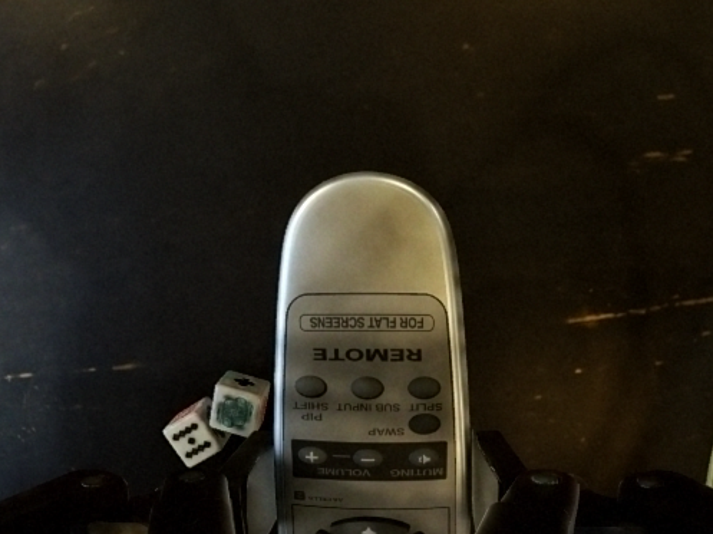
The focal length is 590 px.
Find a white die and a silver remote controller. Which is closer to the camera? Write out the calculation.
White die: at (235, 408), depth: about 18.1 cm
Silver remote controller: at (363, 468), depth: about 12.6 cm
Depths: 12.6 < 18.1
Closer to the camera: silver remote controller
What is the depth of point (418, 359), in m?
0.121
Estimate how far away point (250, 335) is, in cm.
19.4
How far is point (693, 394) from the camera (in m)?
0.200
